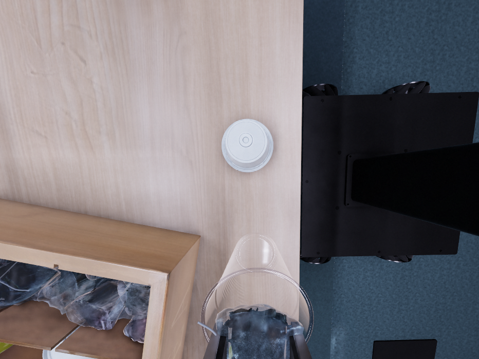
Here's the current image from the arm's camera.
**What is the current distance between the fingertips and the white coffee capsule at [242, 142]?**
5.4 inches from the fingertips.

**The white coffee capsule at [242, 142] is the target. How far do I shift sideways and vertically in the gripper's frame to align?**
It's 0.4 inches to the left and 4.7 inches up.

